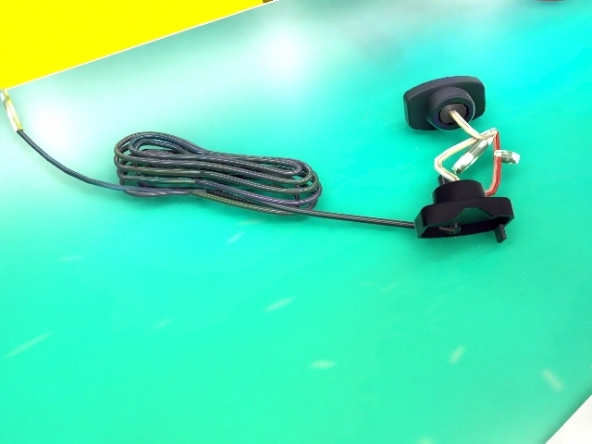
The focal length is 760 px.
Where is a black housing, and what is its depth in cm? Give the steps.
Position in the image: (465, 87)
Edges: (403, 103), (485, 103)
Size in pixels = 485 - 403 = 82 px
True size ≈ 5.3 cm
Distance = focal length * true size / size in pixels = 760 * 5.3 / 82 = 49.1 cm
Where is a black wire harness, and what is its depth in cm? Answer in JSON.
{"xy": [234, 172], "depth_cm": 44.6}
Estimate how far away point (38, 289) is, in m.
0.421
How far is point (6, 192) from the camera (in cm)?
47.7
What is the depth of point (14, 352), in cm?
39.3
